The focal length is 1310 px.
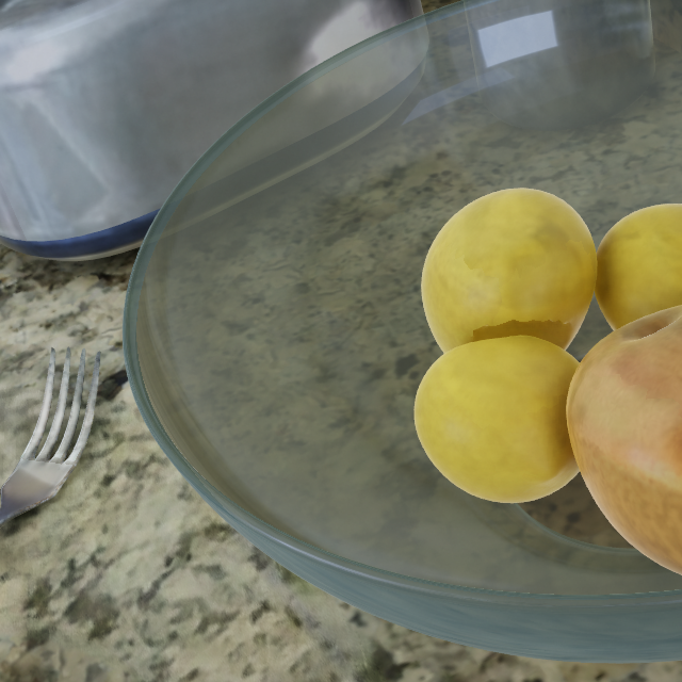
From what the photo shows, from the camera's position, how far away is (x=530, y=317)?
40.9 cm

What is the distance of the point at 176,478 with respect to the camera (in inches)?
19.00

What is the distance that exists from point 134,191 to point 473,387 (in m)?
0.230

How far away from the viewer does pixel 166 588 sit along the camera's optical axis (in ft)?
1.452

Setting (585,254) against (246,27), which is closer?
(585,254)

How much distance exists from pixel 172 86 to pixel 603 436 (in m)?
0.276

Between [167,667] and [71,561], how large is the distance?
0.219ft

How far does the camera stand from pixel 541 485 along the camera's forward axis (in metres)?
0.399

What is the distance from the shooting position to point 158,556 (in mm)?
455

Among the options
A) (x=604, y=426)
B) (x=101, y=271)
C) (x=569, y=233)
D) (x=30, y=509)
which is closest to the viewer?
(x=604, y=426)

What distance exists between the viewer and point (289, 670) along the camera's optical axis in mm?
405

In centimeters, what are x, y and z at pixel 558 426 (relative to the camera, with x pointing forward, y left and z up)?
(38.9, -6.5, -2.6)

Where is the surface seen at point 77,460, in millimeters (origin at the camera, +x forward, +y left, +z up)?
(499, 101, -46)

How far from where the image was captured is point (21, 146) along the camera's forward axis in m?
0.546

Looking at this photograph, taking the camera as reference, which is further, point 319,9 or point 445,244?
point 319,9

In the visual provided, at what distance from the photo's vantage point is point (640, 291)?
413 millimetres

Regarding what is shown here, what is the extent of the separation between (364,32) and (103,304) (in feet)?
0.551
